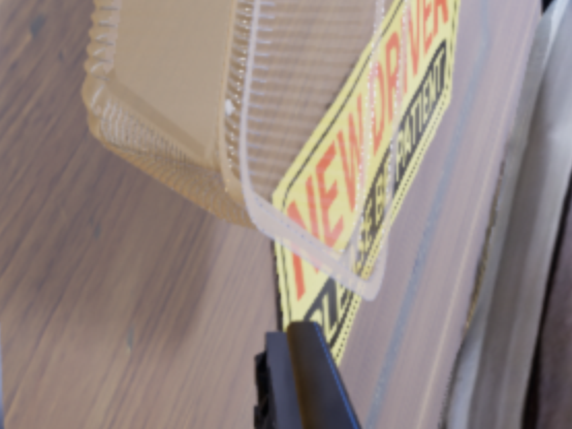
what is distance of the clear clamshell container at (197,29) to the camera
10.0 inches.

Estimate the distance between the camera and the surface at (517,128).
36.7 inches.

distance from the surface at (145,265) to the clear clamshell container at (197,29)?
3.5 inches.

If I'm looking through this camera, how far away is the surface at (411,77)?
23.1 inches.

